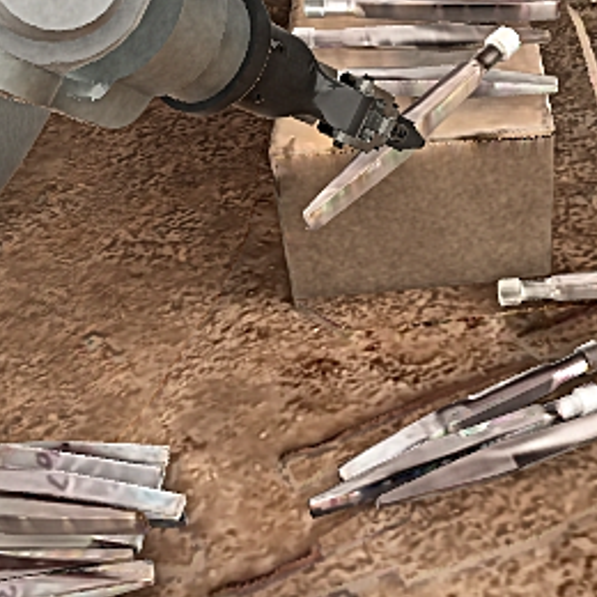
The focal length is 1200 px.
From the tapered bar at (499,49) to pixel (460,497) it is 29.6 cm.
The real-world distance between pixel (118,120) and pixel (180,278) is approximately 42.2 cm.
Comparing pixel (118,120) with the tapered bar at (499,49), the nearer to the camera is pixel (118,120).
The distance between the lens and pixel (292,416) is 86.3 cm.
